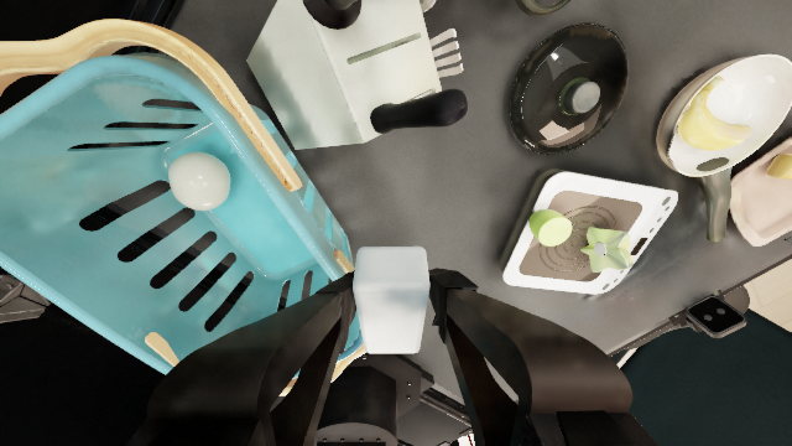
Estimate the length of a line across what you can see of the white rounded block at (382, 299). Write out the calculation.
True span ≈ 2.9 cm
Endpoints: (355, 299), (427, 299)
Span in pixels = 427 − 355 = 72 px
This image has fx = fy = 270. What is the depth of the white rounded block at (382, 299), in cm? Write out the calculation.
Depth = focal length × true span / span in pixels = 270 × 2.9 / 72 = 10.9 cm
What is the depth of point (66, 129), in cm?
15.3
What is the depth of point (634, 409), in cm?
81.5
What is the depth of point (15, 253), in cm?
16.8
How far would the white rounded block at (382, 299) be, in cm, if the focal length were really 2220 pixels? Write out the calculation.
Depth = focal length × true span / span in pixels = 2220 × 2.9 / 72 = 89.4 cm
